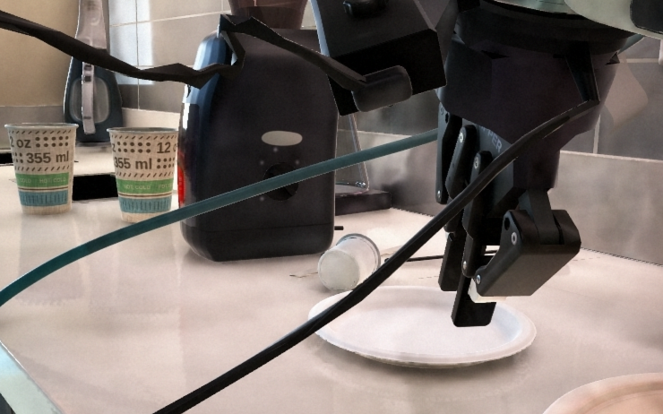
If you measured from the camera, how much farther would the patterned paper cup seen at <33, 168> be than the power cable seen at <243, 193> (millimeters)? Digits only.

361

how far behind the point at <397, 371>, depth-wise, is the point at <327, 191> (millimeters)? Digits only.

270

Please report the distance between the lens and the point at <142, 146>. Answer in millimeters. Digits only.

819

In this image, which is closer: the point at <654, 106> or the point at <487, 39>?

point at <487, 39>

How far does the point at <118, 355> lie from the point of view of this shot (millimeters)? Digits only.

439

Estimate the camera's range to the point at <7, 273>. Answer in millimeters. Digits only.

615

